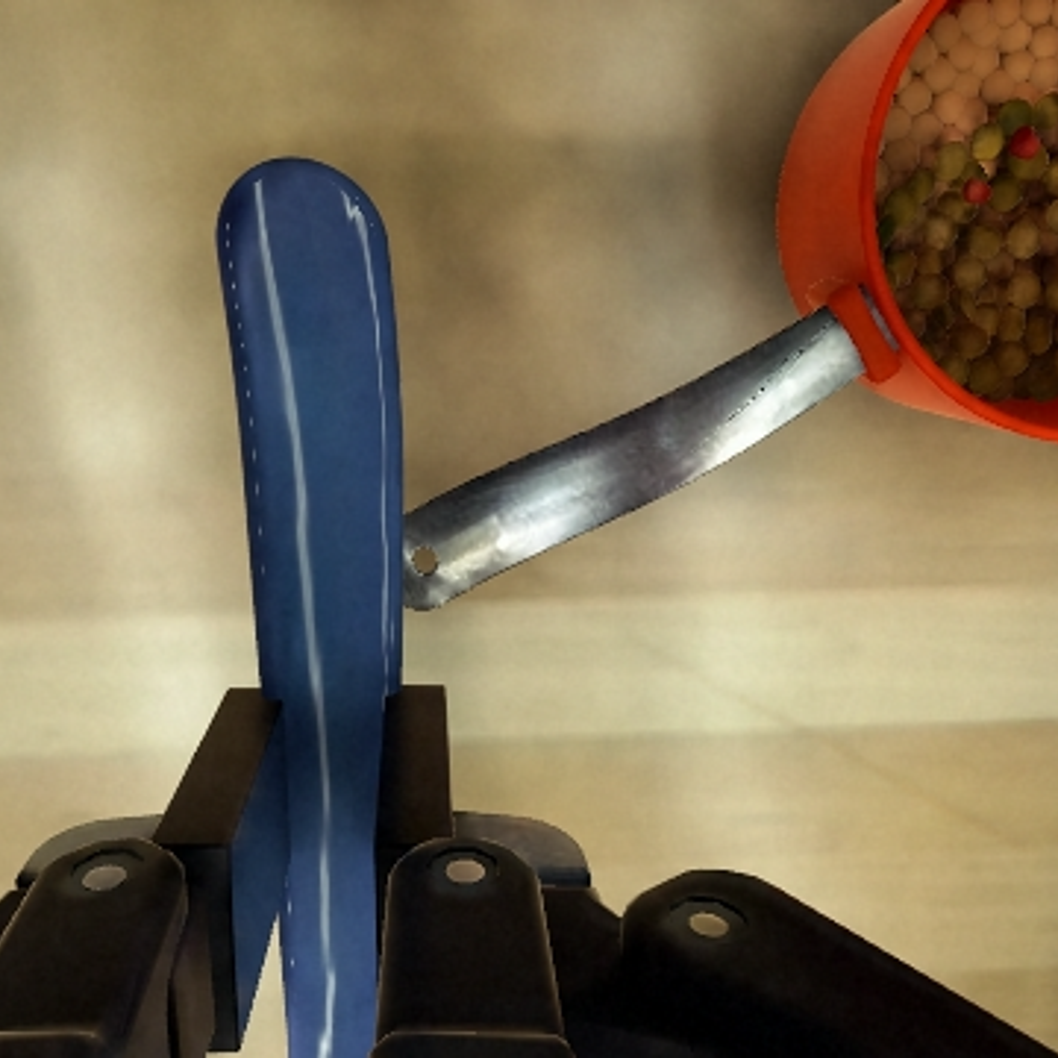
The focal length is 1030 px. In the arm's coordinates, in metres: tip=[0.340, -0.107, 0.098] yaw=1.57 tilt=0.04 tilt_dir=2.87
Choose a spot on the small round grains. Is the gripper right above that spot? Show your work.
Small round grains: pixel (968, 236)
Where the gripper would land: (358, 618)
Offset right in the image ≈ 0.100 m
Offset up in the image ≈ 0.067 m
Image right, in the arm's axes = (cos(yaw), sin(yaw)) = (cos(1.57), sin(1.57)) = (0.001, 1.000)
Image up, in the arm's axes = (-sin(yaw), cos(yaw)) = (-1.000, 0.001)
Move = offset right × image right + offset up × image up = 0.100 × (0.001, 1.000) + 0.067 × (-1.000, 0.001) = (-0.067, 0.100) m
Goal = tip + move = (0.340, -0.107) + (-0.067, 0.100) = (0.273, -0.007) m
Distance to move = √((-0.067)² + 0.100²) = 0.120 m
Lined up (within 0.02 m)? 0.120 ≥ 0.02, so no
